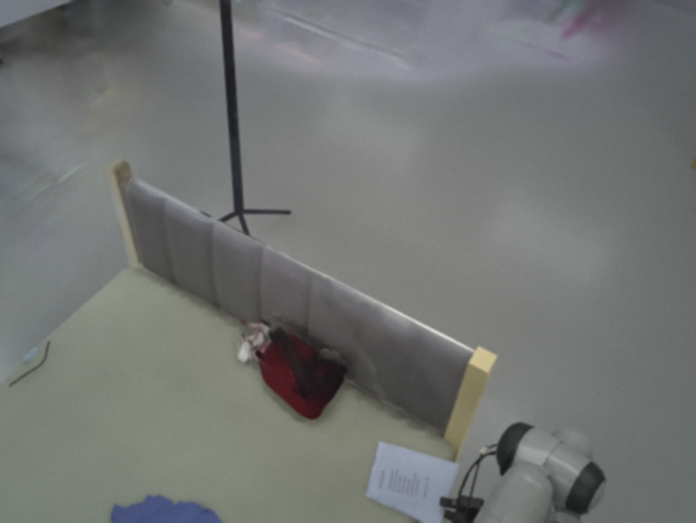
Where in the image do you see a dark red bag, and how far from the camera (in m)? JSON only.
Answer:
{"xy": [316, 370], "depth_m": 2.040}

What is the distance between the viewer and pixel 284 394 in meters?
2.052

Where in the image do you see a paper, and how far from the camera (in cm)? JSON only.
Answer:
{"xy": [422, 476], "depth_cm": 196.4}

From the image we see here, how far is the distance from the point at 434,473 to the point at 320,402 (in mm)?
352

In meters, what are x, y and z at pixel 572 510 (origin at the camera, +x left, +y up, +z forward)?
(-0.424, -0.470, 1.424)

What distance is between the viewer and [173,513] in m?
1.862

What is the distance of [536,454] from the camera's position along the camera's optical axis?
57.15 inches

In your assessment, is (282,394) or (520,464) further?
(282,394)

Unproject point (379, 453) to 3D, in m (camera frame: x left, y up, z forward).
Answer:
(-0.083, -0.507, 1.999)

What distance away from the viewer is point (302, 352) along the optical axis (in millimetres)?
2037

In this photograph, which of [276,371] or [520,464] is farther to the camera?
[276,371]

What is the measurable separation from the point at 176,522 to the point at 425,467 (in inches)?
25.29

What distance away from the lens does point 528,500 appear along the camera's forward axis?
1.363 m

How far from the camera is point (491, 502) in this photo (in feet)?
4.568

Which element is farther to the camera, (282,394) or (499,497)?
(282,394)

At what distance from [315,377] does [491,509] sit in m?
0.755

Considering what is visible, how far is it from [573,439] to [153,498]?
1029mm

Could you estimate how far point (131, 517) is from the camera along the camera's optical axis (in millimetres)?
1847

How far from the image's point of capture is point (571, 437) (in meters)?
1.538
